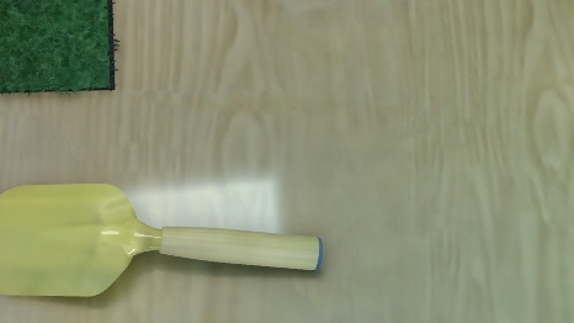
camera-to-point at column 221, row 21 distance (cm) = 54.8
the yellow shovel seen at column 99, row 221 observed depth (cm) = 47.0
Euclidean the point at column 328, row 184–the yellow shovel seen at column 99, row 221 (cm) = 14.3
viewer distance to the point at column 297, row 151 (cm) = 52.3
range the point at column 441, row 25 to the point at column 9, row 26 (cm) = 28.6
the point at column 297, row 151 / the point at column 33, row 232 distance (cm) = 16.7
